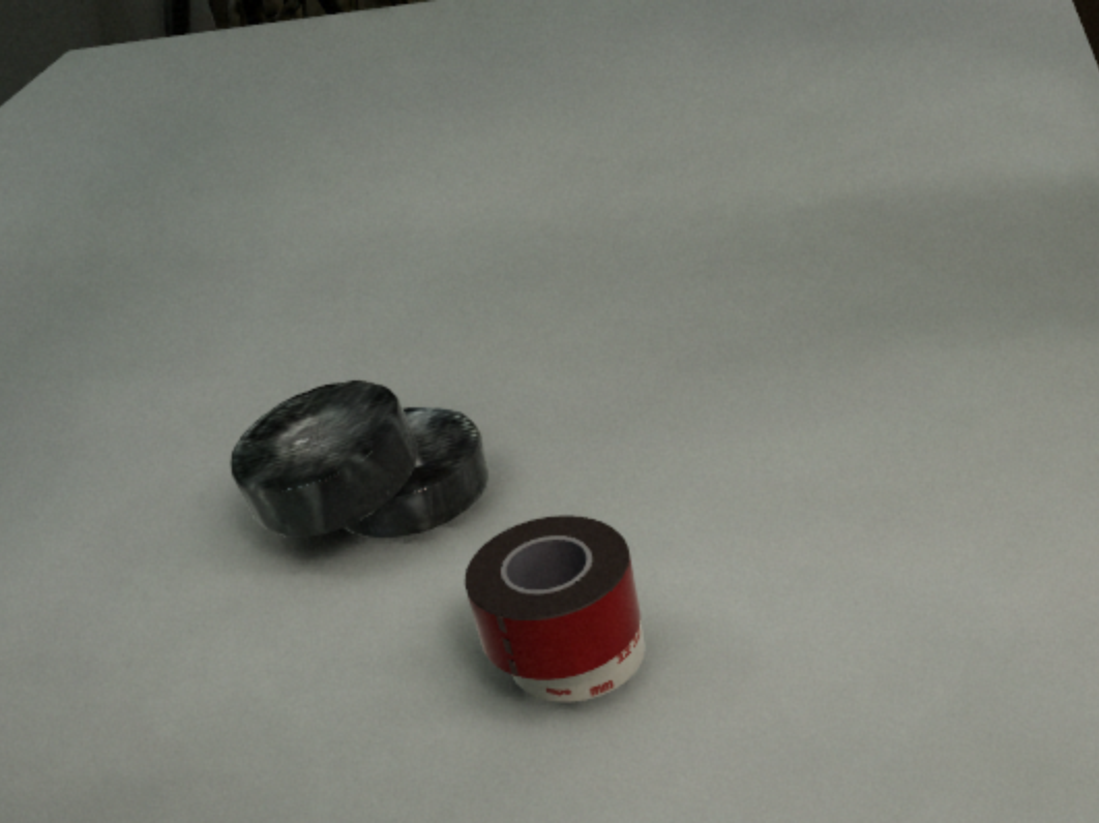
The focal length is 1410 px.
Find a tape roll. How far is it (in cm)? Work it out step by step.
Position in the image: (568, 604)
Endpoints: (473, 614), (634, 581)
Apparent size = √((634 − 473)² + (614 − 581)²) = 164 px
Actual size ≈ 5.1 cm
Depth = focal length × actual size ÷ apparent size = 1410 × 5.1 ÷ 164 = 43.8 cm
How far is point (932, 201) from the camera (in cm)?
70.0
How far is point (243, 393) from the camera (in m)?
0.666
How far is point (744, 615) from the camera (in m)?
0.479
